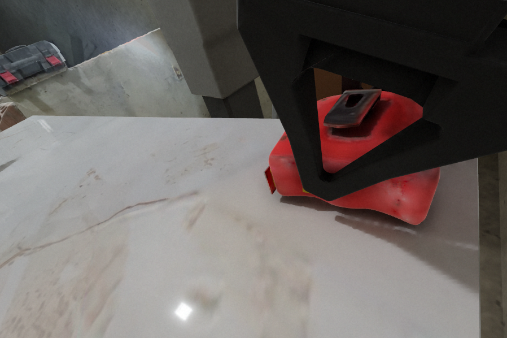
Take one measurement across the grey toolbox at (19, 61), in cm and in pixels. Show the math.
True span: about 20.6 cm
Edge pixels: (13, 47), (30, 85)
Apparent span = sqrt((30 - 13)^2 + (85 - 47)^2) = 42 px
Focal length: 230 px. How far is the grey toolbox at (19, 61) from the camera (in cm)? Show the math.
Depth = focal length * true span / apparent span = 230 * 20.6 / 42 = 112.8 cm
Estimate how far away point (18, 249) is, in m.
0.175
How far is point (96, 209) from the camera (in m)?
0.184
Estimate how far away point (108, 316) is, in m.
0.112
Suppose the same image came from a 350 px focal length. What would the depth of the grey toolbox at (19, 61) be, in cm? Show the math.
Depth = focal length * true span / apparent span = 350 * 20.6 / 42 = 171.7 cm
